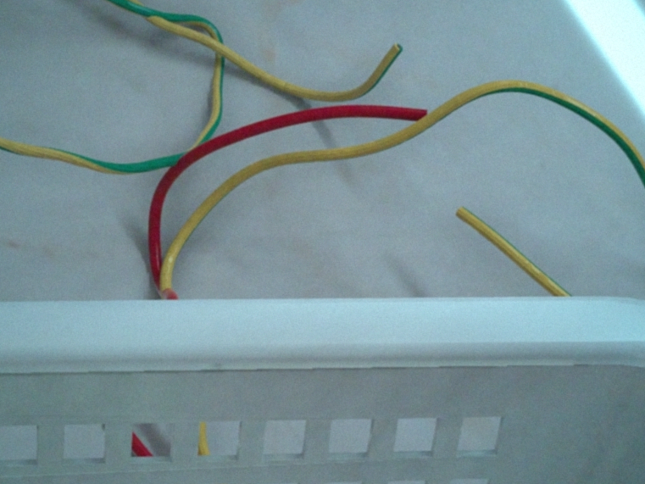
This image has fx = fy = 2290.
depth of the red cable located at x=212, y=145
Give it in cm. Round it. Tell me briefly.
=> Around 59 cm.
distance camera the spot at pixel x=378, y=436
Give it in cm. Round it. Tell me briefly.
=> Approximately 36 cm.
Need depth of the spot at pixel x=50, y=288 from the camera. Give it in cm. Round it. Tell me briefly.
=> The camera is 60 cm from the spot at pixel x=50, y=288.
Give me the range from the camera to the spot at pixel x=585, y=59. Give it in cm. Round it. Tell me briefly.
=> The depth is 64 cm.
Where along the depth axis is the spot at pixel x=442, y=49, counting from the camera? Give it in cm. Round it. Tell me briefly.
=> Maybe 64 cm.
